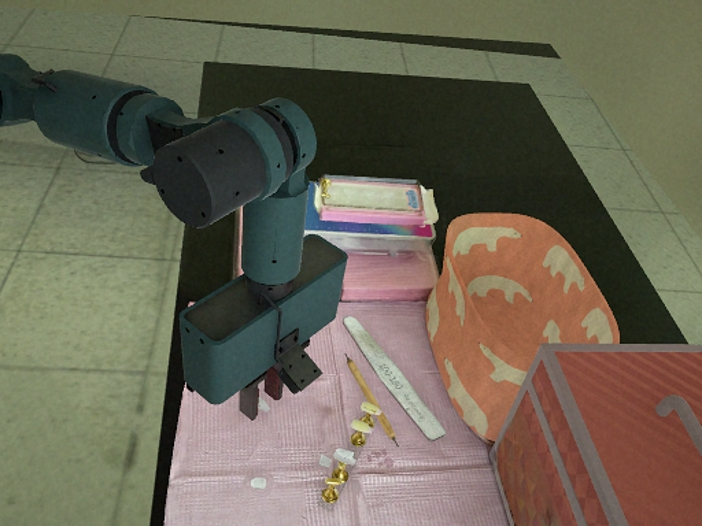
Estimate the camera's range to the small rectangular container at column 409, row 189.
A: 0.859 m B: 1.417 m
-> A
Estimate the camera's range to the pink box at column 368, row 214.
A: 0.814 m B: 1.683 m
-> A
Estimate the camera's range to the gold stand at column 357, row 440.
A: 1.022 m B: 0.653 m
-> B
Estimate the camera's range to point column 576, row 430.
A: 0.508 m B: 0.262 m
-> A
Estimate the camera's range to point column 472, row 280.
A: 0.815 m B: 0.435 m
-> A
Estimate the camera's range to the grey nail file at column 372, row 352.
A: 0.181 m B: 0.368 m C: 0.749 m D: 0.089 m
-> C
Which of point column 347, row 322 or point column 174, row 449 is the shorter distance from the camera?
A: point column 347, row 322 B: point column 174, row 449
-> B
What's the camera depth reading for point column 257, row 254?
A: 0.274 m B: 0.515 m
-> B
